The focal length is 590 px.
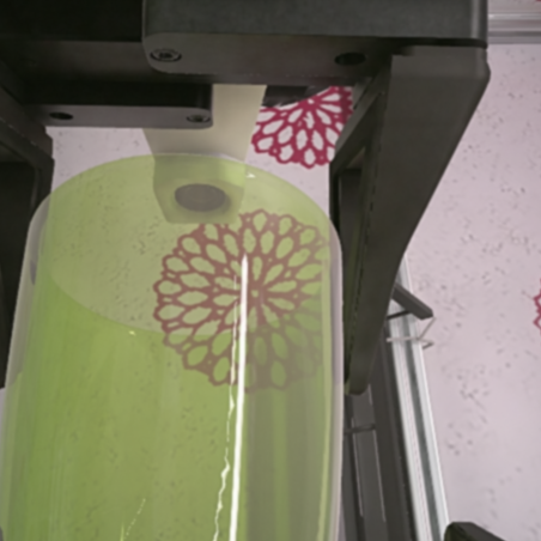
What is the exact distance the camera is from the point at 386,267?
133 mm

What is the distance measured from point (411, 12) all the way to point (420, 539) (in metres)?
0.451

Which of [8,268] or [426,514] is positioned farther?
[426,514]

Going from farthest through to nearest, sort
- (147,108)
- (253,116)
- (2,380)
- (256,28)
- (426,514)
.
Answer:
(426,514) → (253,116) → (147,108) → (2,380) → (256,28)

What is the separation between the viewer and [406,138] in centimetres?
12.4

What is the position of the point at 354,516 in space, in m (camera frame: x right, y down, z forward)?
(0.059, 0.172, 0.421)

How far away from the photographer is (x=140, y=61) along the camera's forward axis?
0.147 meters

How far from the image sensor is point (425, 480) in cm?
50.6

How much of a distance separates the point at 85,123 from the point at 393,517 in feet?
1.078

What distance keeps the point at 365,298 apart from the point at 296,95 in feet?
0.569

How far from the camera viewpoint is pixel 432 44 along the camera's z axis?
123mm

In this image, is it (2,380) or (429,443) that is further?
(429,443)

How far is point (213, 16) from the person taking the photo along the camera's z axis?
0.382ft

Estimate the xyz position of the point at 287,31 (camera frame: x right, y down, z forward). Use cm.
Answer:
(0.3, -4.7, 11.7)

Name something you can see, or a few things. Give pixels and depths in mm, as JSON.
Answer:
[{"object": "short green clear cup", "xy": [194, 350], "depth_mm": 105}]

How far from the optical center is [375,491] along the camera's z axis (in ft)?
1.497

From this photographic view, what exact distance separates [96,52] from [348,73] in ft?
0.200

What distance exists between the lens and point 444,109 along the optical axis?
0.122 metres
